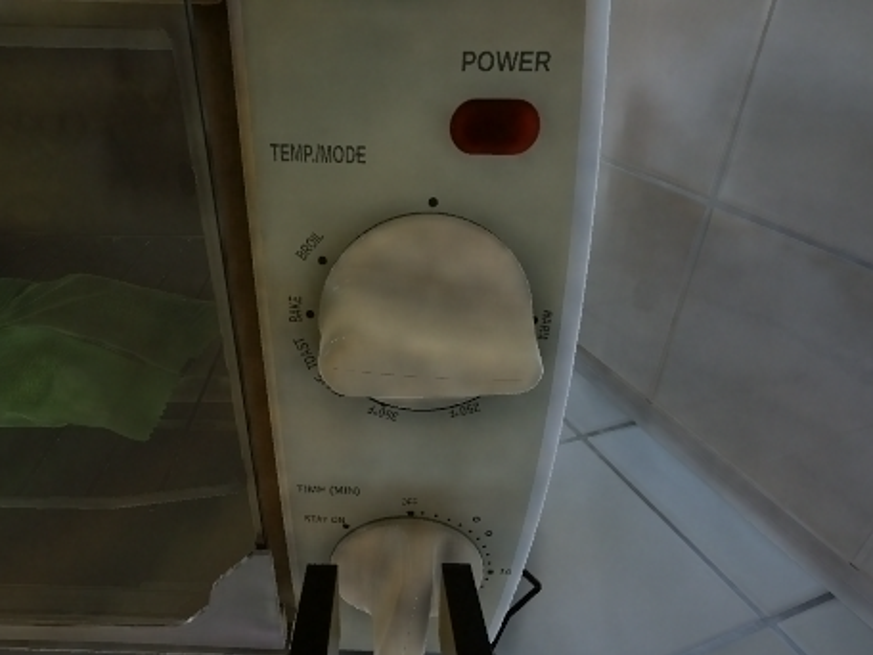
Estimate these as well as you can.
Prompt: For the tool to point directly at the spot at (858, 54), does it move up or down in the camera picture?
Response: up

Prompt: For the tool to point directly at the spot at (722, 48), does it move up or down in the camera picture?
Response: up

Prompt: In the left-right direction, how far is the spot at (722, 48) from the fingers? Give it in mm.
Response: right 130 millimeters

